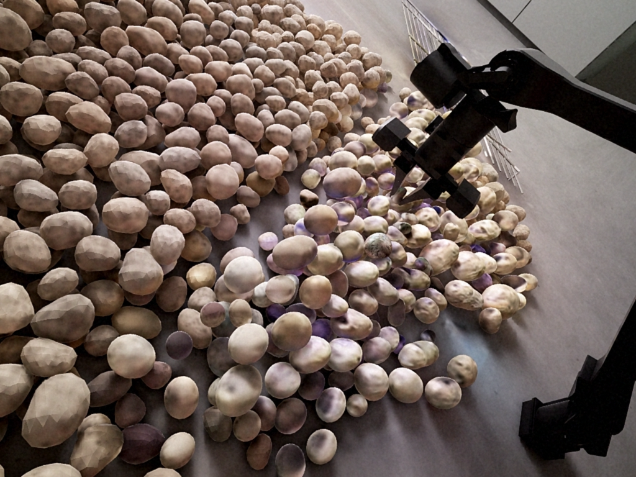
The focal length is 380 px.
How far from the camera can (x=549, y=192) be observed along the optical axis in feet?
3.740

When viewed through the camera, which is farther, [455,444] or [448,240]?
[448,240]

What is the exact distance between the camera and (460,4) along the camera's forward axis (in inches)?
77.34

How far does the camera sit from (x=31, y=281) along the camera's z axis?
0.410 metres

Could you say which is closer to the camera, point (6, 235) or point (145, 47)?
point (6, 235)

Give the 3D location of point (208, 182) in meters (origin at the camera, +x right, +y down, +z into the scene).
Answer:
(-0.149, -0.077, 0.515)

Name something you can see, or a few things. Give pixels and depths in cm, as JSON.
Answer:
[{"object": "wire shelf", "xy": [421, 13], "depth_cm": 144.0}]

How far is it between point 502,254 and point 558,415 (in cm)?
31.7

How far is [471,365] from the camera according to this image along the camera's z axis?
1.850 feet

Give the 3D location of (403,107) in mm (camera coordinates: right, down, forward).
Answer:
(190, -292, 837)

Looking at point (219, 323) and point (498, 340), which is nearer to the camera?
point (219, 323)

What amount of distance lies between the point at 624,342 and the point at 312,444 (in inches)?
15.51

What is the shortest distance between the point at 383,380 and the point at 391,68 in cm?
96.5

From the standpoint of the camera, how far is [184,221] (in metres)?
0.466

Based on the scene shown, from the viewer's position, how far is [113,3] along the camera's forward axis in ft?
2.263

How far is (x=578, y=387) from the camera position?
1.642 feet

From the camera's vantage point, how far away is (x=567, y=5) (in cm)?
185.4

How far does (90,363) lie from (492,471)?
540mm
